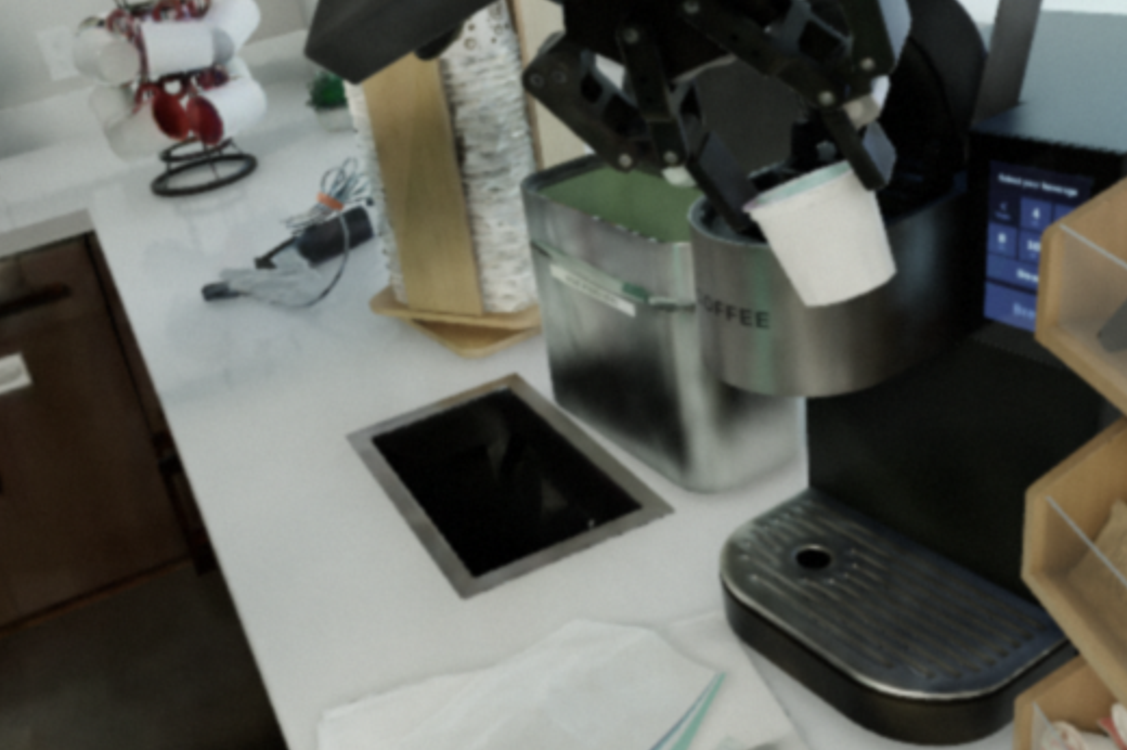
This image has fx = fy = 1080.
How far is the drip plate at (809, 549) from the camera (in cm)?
65.5
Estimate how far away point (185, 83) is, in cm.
189.3
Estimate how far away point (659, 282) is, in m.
0.794
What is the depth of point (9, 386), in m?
2.061
